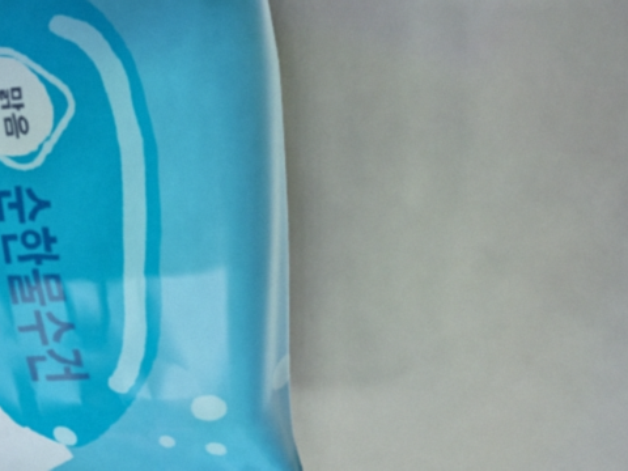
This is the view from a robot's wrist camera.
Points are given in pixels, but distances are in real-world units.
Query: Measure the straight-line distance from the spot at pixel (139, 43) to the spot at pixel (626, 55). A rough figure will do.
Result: About 11 cm, straight-line.
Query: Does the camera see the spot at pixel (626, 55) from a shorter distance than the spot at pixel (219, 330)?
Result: No.
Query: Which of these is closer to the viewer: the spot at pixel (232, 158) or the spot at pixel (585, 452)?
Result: Closer: the spot at pixel (232, 158)
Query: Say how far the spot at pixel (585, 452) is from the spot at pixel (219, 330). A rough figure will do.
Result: Just about 11 cm.
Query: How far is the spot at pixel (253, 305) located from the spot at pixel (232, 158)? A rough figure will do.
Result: Close to 3 cm.
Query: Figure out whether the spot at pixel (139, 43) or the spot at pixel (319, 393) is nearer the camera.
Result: The spot at pixel (139, 43) is nearer the lens.
